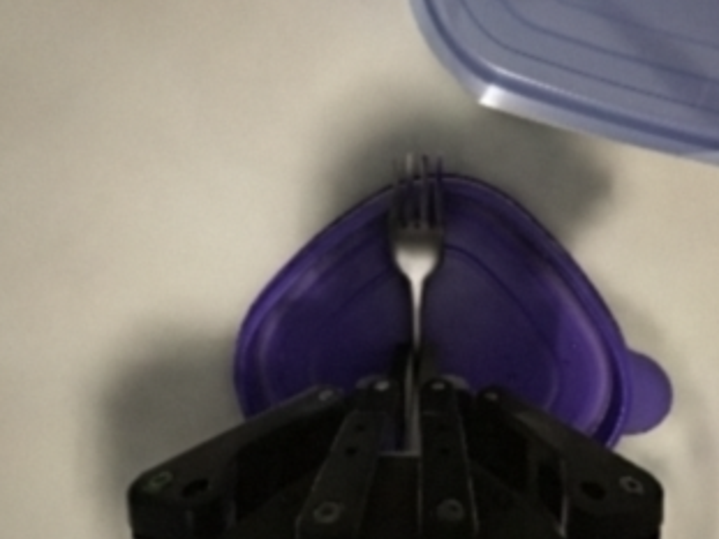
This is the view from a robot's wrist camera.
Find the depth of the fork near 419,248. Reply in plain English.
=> It's roughly 17.0 centimetres from the lens.
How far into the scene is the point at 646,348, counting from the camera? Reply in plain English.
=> Its depth is about 16.3 centimetres.
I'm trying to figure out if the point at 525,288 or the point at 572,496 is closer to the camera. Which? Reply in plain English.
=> the point at 572,496
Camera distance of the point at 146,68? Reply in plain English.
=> Its depth is about 18.8 centimetres.
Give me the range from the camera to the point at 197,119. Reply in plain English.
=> The camera is 18.8 centimetres from the point at 197,119.
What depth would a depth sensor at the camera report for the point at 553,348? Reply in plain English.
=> Looks like 17.1 centimetres.
